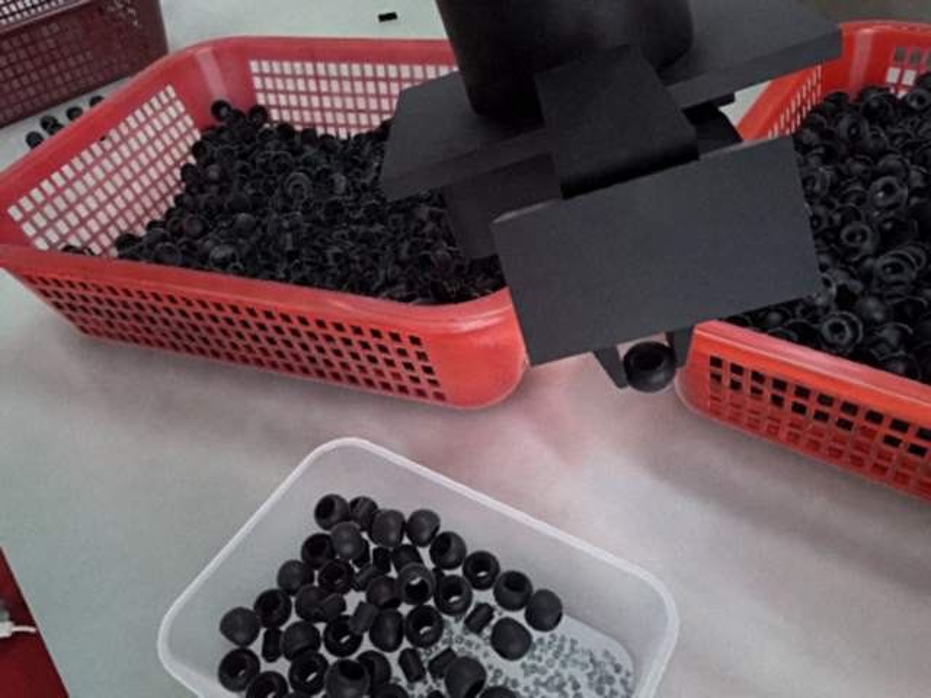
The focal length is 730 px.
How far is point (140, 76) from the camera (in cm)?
57.6
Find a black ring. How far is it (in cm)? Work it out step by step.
Location: (648, 368)
Edge pixels: (641, 341), (658, 393)
Size in the image = sqrt((658 - 641)^2 + (393 - 341)^2) = 55 px
Physical size: about 1.8 cm
Depth = focal length * physical size / size in the image = 730 * 1.8 / 55 = 23.9 cm
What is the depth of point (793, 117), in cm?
46.3
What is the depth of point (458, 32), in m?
0.165
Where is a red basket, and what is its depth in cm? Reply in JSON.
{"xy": [812, 441], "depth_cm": 36.4}
